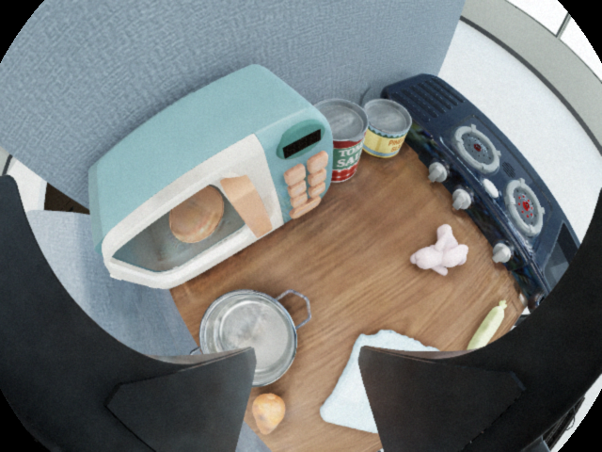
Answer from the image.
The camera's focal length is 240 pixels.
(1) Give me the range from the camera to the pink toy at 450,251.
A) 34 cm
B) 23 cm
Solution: B
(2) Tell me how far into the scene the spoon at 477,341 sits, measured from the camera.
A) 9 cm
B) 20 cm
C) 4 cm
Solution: B
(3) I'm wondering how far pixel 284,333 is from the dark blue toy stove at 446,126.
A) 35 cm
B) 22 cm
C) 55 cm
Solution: A
